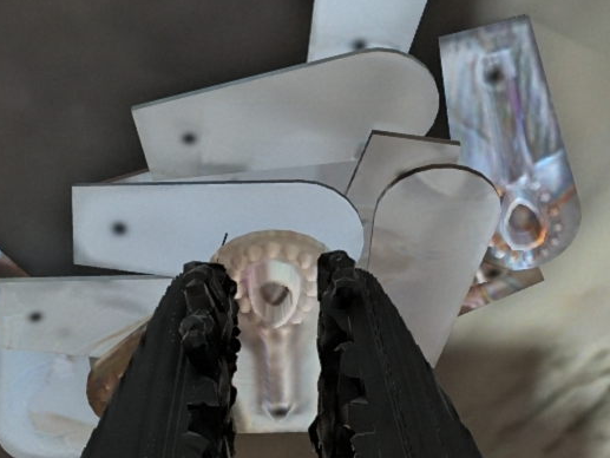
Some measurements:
Prompt: Which is nearer to the camera, would you say: the spot at pixel (220, 126) or the spot at pixel (169, 398)?
Response: spot at pixel (169, 398)

Prompt: the spot at pixel (136, 218) further than 8cm from cam
Response: yes

Prompt: Please estimate how far the spot at pixel (152, 387) lies from the spot at pixel (276, 267). In centimeters, please. Roughly is fine. Number only.
Response: 2

Prompt: Compared with the spot at pixel (152, 387), is the spot at pixel (276, 267) farther from the camera?
Response: yes

Prompt: Guess how far the spot at pixel (209, 307) is from the lens. In centimeters, please. Roughly is fine. Number only.
Response: 10

Prompt: Estimate how far from the lens the spot at pixel (257, 133) is. In centimeters, please. Roughly is fine. Number only.
Response: 12

